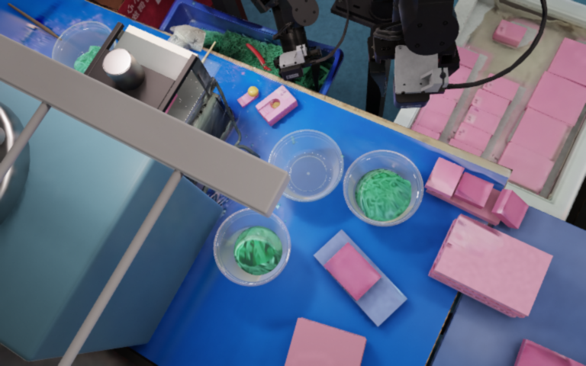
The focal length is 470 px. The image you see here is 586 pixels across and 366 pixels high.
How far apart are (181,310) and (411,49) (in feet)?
2.014

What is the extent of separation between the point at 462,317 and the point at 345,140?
14.96 inches

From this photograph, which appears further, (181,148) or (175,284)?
(175,284)

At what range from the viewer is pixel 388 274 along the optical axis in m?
0.830

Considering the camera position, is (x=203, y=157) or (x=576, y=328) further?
(x=576, y=328)

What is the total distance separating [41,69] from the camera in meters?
0.406

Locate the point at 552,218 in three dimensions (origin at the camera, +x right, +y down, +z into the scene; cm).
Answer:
(45.6, 6.2, 82.1)

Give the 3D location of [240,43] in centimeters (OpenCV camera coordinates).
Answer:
(-12.7, -33.7, 112.9)

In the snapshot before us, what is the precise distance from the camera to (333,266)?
2.654 ft

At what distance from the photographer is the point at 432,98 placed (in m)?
1.083

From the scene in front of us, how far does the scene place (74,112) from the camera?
0.390 m

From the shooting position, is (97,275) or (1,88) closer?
(97,275)

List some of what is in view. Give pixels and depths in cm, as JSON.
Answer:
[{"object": "pink mold", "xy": [284, 98], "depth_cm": 91.6}, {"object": "light pink block", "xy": [508, 268], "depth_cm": 73.0}, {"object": "clear plastic tub", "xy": [313, 183], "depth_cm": 88.9}, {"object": "pink rectangular block", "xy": [477, 189], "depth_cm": 81.4}]

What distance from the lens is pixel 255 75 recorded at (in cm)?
96.8

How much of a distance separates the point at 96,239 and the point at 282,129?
0.460 meters

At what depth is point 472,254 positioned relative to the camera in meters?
0.742

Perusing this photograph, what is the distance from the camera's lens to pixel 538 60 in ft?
3.612

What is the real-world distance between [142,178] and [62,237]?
119 millimetres
